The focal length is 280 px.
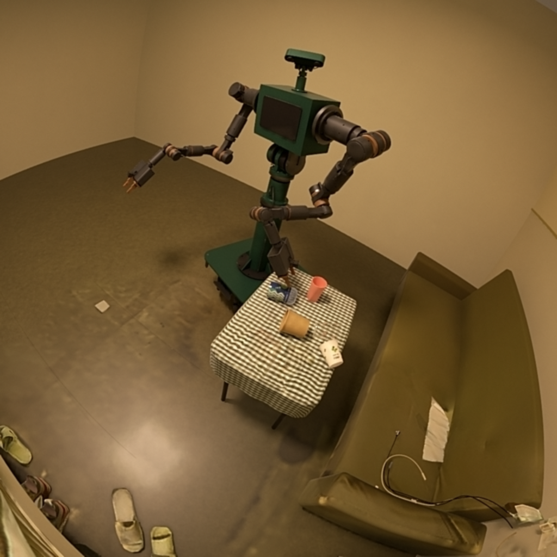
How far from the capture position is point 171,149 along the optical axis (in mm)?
1168

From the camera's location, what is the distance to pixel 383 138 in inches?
33.29

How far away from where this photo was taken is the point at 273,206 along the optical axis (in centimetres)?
131.7

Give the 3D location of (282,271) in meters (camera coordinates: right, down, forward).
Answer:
(0.015, -0.025, 1.026)

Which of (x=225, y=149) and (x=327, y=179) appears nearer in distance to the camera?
(x=327, y=179)

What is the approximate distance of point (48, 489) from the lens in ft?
2.108

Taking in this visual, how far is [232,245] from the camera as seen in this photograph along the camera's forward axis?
173.4 centimetres

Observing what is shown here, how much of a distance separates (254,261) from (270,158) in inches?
22.71

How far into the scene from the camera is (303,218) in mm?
1094

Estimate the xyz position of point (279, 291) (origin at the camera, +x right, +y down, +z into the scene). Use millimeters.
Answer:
(3, 50, 1108)

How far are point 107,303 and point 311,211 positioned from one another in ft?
4.201

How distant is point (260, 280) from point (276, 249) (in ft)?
1.802

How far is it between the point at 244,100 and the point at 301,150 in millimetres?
490

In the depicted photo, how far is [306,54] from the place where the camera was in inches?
32.75

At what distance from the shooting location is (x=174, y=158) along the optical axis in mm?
1184

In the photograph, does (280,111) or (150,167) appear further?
(150,167)
